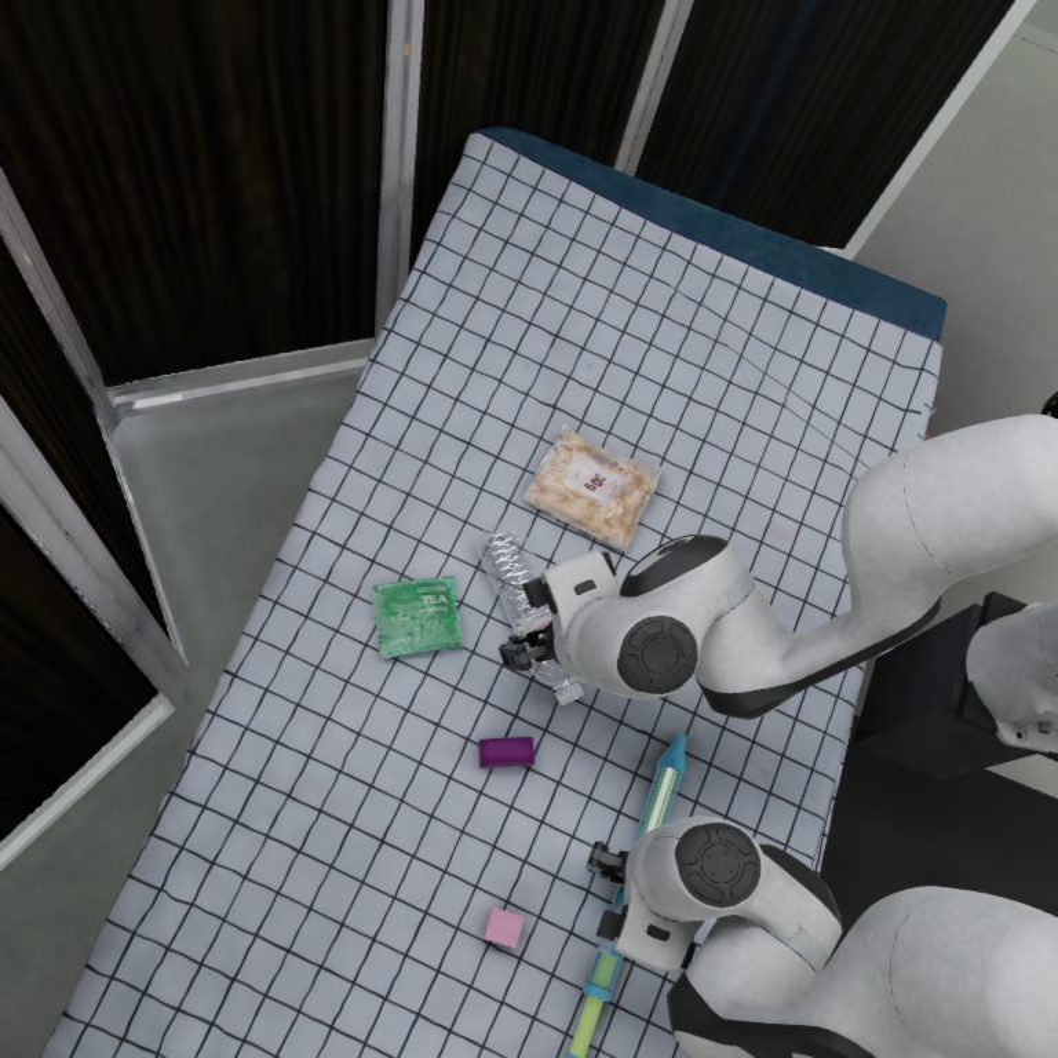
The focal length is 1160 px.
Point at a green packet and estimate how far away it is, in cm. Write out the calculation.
Location: (398, 616)
Edge pixels: (374, 622), (457, 610)
Apparent span = sqrt((457 - 374)**2 + (622 - 610)**2) = 84 px
True span ~ 9.7 cm
Depth = focal length * true span / apparent span = 1160 * 9.7 / 84 = 134.0 cm
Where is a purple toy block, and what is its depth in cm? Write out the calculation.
Location: (513, 758)
Edge pixels: (478, 753), (534, 751)
Apparent span = sqrt((534 - 478)**2 + (753 - 751)**2) = 56 px
True span ~ 6.3 cm
Depth = focal length * true span / apparent span = 1160 * 6.3 / 56 = 130.5 cm
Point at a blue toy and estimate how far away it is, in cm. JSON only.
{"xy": [598, 984], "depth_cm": 122.6}
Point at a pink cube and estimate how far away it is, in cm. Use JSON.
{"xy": [499, 933], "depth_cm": 122.6}
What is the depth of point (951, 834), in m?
1.876
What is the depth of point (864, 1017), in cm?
79.1
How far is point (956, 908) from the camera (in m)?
0.749
